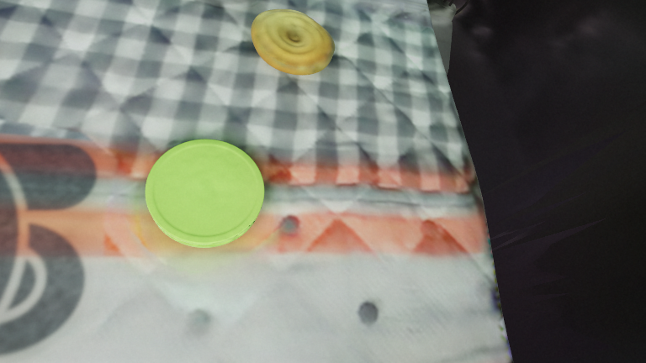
For my lab report, what is the width of the golden round cookie at pixel (288,43), in meters?
0.043m
How much distance separates the camera from the golden round cookie at pixel (288,43), in meters?
0.176m
